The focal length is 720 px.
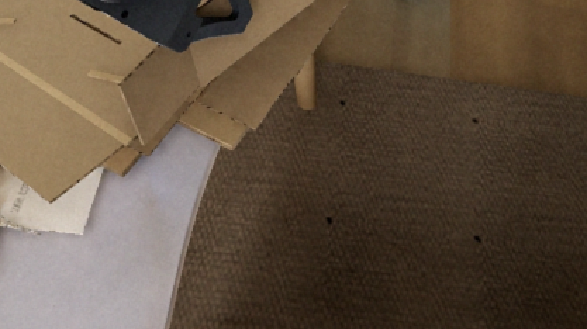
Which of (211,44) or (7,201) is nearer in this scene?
(211,44)

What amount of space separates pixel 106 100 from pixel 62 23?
0.092 meters

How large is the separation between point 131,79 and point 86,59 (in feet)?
0.339

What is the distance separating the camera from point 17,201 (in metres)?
0.452

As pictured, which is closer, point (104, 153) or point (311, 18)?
point (104, 153)

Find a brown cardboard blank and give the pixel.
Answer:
(223, 130)

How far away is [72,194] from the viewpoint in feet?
1.497

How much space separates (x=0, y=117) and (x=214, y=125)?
0.130 metres

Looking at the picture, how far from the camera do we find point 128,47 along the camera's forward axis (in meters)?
0.459

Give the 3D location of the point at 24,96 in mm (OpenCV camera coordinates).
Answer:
(-160, -41, 441)

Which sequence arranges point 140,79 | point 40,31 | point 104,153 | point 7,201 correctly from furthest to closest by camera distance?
1. point 40,31
2. point 7,201
3. point 104,153
4. point 140,79

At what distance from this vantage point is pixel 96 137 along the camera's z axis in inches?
16.08

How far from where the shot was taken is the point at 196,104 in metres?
0.495

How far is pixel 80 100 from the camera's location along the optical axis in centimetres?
43.1

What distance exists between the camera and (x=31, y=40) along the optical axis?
0.478 meters

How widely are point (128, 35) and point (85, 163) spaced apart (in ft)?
0.356

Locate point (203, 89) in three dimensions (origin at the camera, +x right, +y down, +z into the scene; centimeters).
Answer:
(-6.2, -5.2, 50.0)

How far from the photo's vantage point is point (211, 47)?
41.5cm
